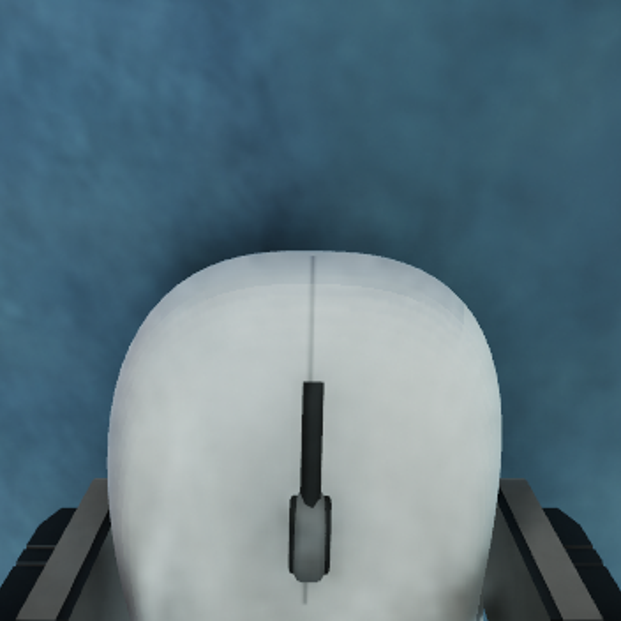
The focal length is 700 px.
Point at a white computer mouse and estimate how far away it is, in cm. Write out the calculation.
Position in the image: (281, 431)
Opposite edges: (108, 478), (499, 478)
Size in the image = 499 - 108 = 391 px
Physical size ≈ 5.5 cm
Depth = focal length × physical size / size in the image = 700 × 5.5 / 391 = 9.8 cm
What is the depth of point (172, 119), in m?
0.125
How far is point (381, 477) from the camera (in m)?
0.094
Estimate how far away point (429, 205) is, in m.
0.130
